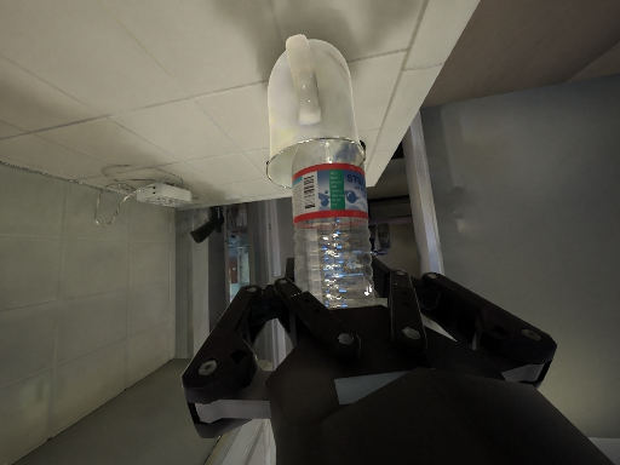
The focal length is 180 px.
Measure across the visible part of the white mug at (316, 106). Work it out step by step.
Actual size ≈ 6.8 cm
Opposite edges: (269, 116), (352, 100)
Size in pixels = √((352 − 269)² + (116 − 100)²) = 85 px
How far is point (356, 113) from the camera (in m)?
0.24
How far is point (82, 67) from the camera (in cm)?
16.0
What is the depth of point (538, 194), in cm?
131.1
